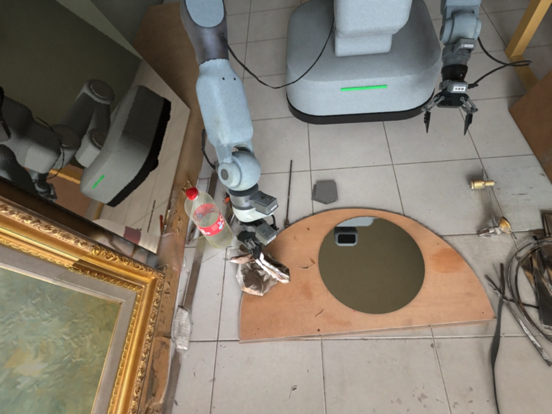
**Question:** What's the as-the-crow-flies distance from the clear bottle @ [213, 232] to the round mirror @ [354, 258] in mm?
**Answer:** Roughly 454 millimeters in a straight line.

**Question:** How far apart, point to point, are the long flat strip @ [193, 283] and the crumpled brown cloth @ [254, 271] in mm?
**Answer:** Straight line: 214 millimeters.

**Question:** What is the Euclidean distance between the point at [235, 197] and the half round wooden board @ [296, 302] in mm?
**Answer:** Roughly 408 millimeters in a straight line.

**Question:** Along the viewing direction, how far away is the clear bottle @ [213, 232] in mm?
**Answer:** That's 996 millimeters.

**Question:** depth from camera for the long flat strip @ [193, 283]
(in mm)
**Answer:** Close to 1063 millimeters.

